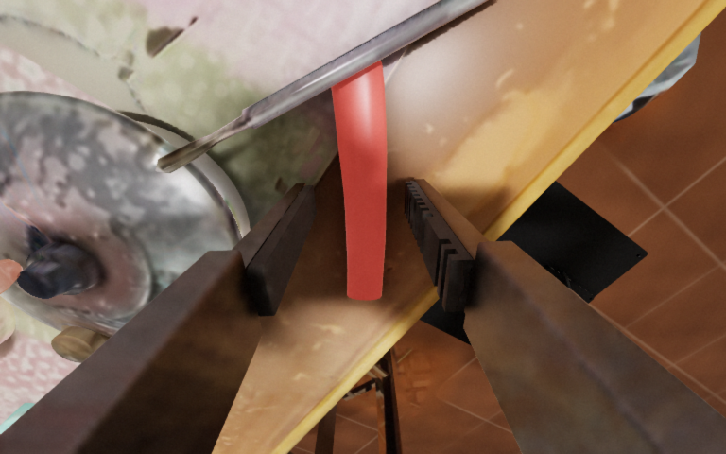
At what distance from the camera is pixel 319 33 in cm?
8.2

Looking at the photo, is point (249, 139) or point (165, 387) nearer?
point (165, 387)

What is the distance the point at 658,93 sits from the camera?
522 millimetres

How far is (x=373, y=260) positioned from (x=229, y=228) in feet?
0.18

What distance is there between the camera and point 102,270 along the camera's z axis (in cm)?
7.5

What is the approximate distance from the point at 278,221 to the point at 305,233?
0.055 ft

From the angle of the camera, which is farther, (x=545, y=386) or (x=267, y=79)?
(x=267, y=79)

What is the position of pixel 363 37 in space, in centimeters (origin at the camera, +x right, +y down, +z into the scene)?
(0.0, -6.1, 8.2)

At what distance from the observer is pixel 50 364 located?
0.15m

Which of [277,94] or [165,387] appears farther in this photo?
[277,94]

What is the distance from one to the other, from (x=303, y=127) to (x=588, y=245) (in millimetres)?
826

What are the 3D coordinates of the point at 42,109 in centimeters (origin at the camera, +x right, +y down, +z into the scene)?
(-7.9, -2.9, 6.3)

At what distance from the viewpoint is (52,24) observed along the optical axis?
80 mm

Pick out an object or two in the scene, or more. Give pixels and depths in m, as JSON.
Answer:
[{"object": "metal dental probe", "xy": [423, 27], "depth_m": 0.069}, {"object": "red stick", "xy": [367, 160], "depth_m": 0.089}]

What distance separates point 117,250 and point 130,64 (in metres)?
0.06

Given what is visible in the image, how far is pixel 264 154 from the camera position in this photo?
98 millimetres

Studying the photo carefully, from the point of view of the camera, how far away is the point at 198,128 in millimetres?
94

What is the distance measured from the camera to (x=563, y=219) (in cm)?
62.6
